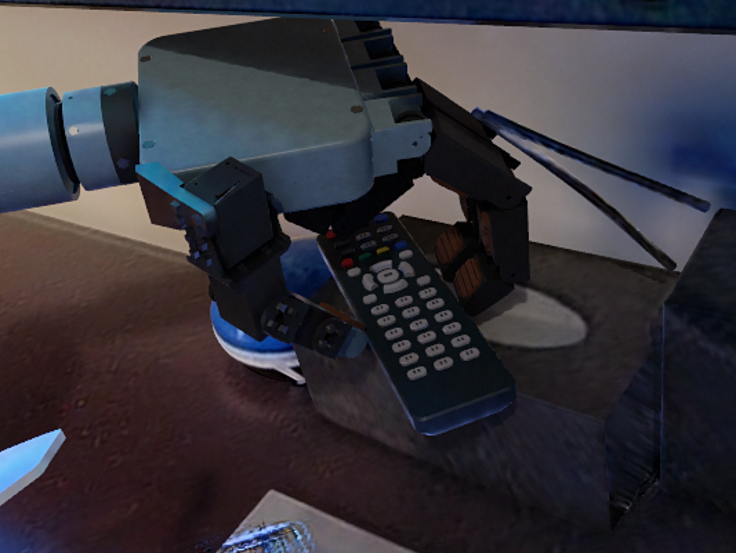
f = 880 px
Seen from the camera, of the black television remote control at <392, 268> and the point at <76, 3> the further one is the black television remote control at <392, 268>.
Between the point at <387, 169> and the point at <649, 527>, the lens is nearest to the point at <387, 169>.
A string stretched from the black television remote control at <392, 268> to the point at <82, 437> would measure 24.5 cm.
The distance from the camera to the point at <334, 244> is 46.8 cm.
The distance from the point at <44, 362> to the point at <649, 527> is 42.1 cm.
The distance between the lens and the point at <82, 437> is 55.0 cm.
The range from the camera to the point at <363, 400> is 47.9 cm.
